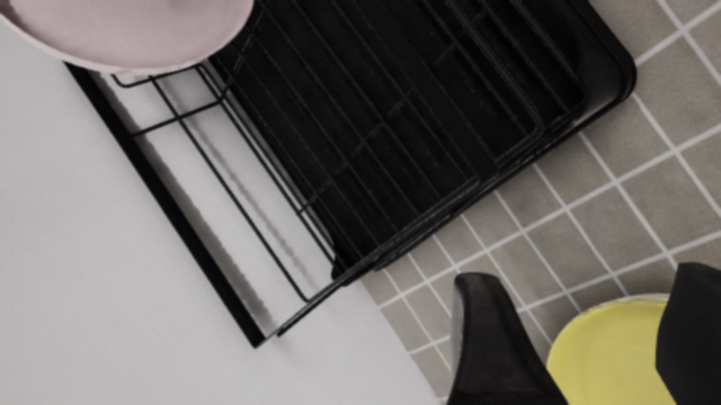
Question: The black dish rack located at x=381, y=19 to point x=172, y=210, how far?
A) 29 centimeters
B) 56 centimeters
C) 107 centimeters
D) 205 centimeters
Answer: A)

Question: Say whether point x=151, y=276 sits closer to the lens than the black dish rack located at x=381, y=19 does.
A) No
B) Yes
Answer: A)

Question: For point x=124, y=0 and point x=172, y=210, which is farther from the camera?
A) point x=172, y=210
B) point x=124, y=0
Answer: A)

Question: Could you estimate how far point x=376, y=317 is from the camera?
A) 58 centimeters
B) 37 centimeters
C) 91 centimeters
D) 144 centimeters
Answer: A)

Question: Would you say point x=162, y=113 lies more than 20 centimeters from where the camera is?
A) No
B) Yes
Answer: B)

